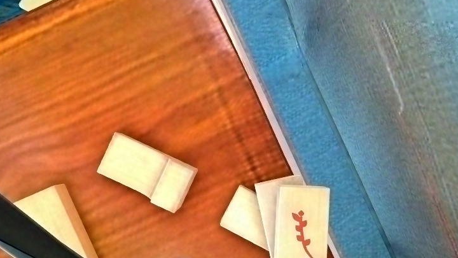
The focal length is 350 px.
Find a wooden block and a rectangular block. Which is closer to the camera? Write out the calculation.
Wooden block: at (161, 172), depth ≈ 22.8 cm
Rectangular block: at (305, 220), depth ≈ 20.4 cm
Compare the depths: 20.4 < 22.8
Answer: rectangular block
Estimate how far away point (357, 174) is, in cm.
50.5
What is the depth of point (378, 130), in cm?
40.5
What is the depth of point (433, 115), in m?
0.313
